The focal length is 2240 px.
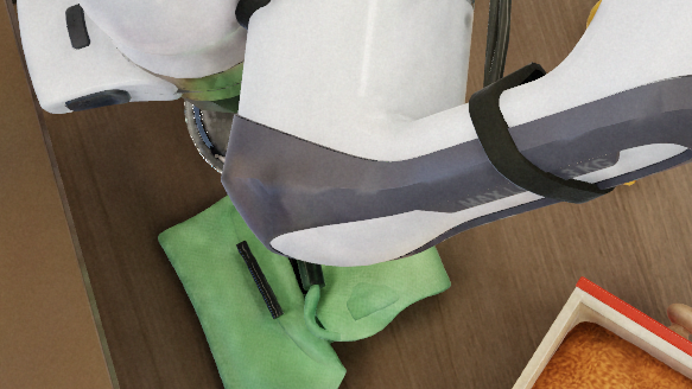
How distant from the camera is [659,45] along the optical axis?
80.1 cm

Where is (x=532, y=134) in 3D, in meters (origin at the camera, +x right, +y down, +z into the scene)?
(0.070, -0.023, 0.842)

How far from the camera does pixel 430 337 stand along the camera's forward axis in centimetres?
127.6

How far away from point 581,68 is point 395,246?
14.2 cm

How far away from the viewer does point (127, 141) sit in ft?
4.34

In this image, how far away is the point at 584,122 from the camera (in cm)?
82.6

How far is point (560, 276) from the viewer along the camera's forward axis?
1.27 m

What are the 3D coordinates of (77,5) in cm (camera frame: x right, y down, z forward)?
(-12.5, -8.8, 105.3)

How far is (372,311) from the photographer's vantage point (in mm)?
1246

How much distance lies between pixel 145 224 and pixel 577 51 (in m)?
0.53

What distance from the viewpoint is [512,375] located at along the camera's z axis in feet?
4.15

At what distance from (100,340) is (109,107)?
207mm

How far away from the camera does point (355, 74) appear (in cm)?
91.3

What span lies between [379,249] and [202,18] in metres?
0.12

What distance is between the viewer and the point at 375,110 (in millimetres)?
908

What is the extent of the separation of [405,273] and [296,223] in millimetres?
336

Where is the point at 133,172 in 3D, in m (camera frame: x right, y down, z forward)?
(-0.124, -0.013, 1.318)

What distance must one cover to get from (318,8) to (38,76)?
0.633 feet
